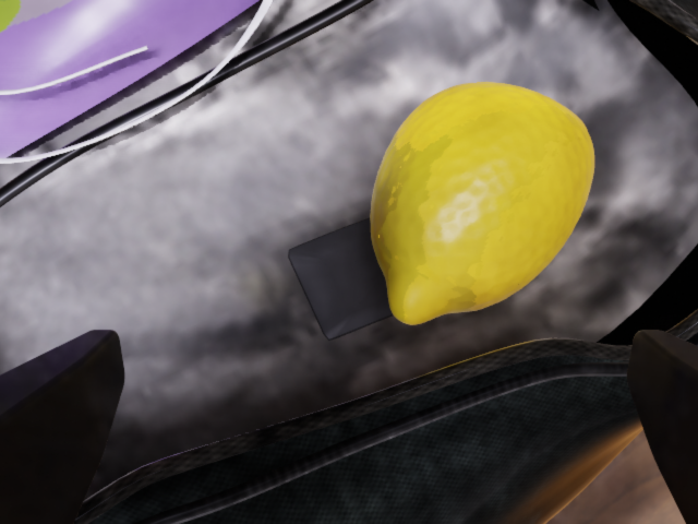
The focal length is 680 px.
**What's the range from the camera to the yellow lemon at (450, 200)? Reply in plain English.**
Measured from the camera, the yellow lemon at (450, 200) is 0.177 m away.

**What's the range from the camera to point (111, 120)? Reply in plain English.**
Measured from the camera, point (111, 120) is 0.233 m away.

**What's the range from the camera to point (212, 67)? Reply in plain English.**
Measured from the camera, point (212, 67) is 0.237 m away.

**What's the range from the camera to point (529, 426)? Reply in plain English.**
Measured from the camera, point (529, 426) is 0.183 m away.

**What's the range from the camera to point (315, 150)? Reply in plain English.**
Measured from the camera, point (315, 150) is 0.234 m away.

